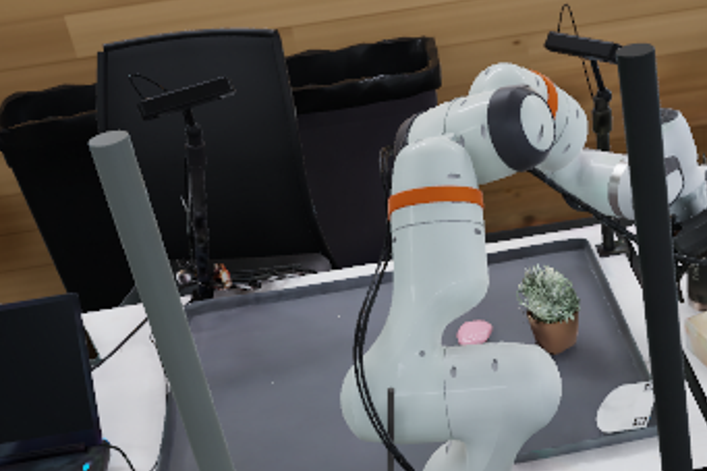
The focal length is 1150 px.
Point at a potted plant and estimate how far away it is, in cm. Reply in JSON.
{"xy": [546, 326], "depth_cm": 192.9}
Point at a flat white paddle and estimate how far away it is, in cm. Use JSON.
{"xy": [637, 409], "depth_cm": 178.4}
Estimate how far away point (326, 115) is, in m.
3.263
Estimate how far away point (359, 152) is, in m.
3.341
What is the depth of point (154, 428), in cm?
193.9
